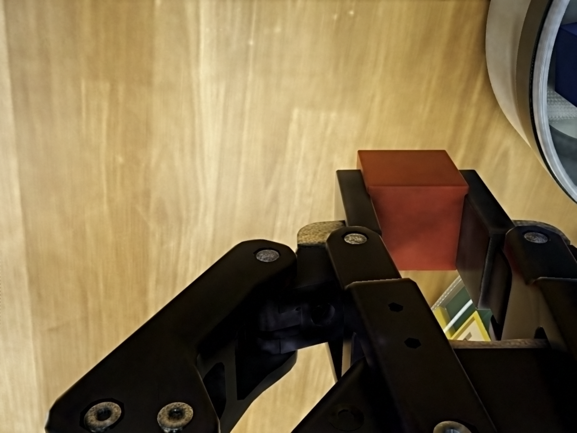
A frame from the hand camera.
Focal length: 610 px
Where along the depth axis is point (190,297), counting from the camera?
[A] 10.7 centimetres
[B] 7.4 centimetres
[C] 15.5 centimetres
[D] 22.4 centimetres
A
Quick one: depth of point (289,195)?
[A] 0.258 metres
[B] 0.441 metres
A
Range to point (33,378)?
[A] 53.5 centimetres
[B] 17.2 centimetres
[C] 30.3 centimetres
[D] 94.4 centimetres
C
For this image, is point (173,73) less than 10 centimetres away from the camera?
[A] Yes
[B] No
B
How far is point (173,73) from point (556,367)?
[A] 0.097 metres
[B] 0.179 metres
B
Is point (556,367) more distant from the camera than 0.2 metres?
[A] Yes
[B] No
B
